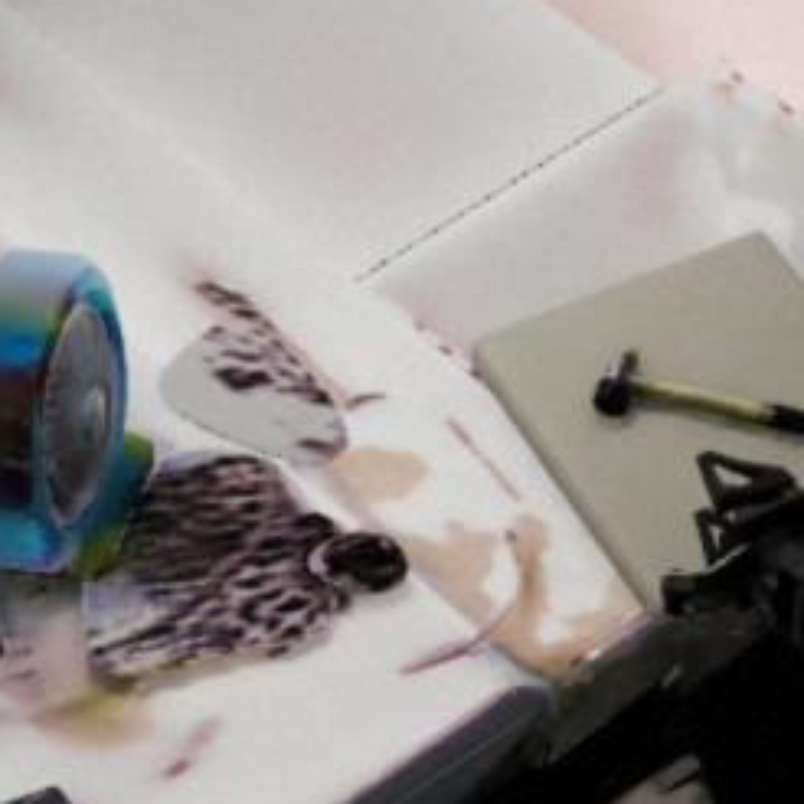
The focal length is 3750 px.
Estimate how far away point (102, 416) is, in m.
3.29
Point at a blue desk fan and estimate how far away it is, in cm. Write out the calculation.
Pixel: (40, 498)
Endpoints: (47, 252), (47, 578)
Size in pixels = 578 − 252 = 326 px
Physical size ≈ 28.4 cm
Depth = focal length × physical size / size in pixels = 3750 × 28.4 / 326 = 326.7 cm
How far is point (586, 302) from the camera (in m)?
3.53
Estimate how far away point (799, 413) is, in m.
3.41
